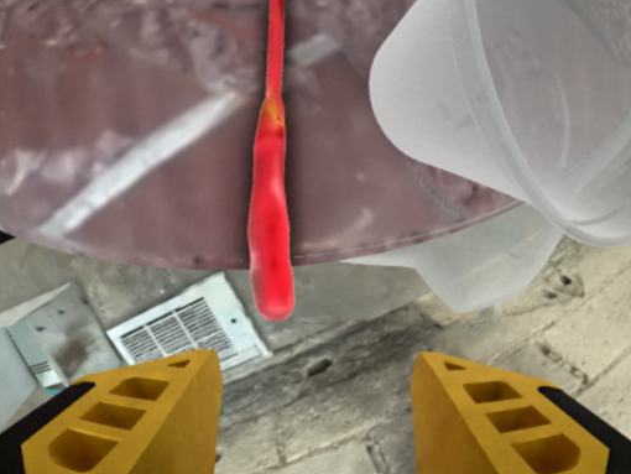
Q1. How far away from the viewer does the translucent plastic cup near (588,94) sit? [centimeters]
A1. It's 13.0 cm away.

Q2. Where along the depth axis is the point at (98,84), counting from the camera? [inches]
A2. 6.5 in, roughly.

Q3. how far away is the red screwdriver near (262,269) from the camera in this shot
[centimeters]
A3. Estimated at 18.1 cm.

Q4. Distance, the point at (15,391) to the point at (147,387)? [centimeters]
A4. Roughly 130.1 cm in a straight line.

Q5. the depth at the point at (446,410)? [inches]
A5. 2.5 in.

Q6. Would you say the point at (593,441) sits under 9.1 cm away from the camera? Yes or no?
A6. Yes.

